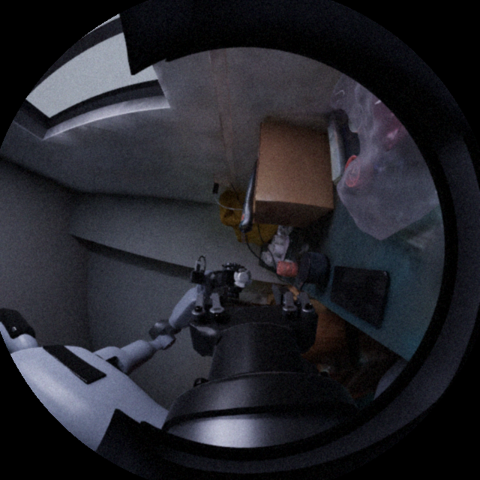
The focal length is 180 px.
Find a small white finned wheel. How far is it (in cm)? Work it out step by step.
Pixel: (244, 282)
Endpoints: (241, 268), (244, 287)
Span in pixels = sqrt((244 - 241)^2 + (287 - 268)^2) = 19 px
True span ≈ 4.1 cm
Depth = focal length * true span / span in pixels = 180 * 4.1 / 19 = 38.8 cm
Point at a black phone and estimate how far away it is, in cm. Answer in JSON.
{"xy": [373, 288], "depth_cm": 18.6}
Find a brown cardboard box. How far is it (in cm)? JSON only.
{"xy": [296, 165], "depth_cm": 37.6}
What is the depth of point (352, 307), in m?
0.227
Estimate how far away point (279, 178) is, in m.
0.377
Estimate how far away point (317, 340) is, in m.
0.597
